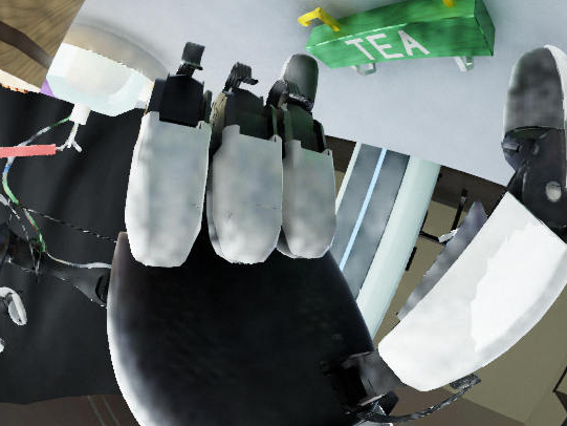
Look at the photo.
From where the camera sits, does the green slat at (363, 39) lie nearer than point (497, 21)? No.
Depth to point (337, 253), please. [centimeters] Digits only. 52.2
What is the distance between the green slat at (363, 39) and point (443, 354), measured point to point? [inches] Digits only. 4.4
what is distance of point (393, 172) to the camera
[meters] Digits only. 0.484
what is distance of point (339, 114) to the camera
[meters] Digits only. 0.246
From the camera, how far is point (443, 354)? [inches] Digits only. 1.9
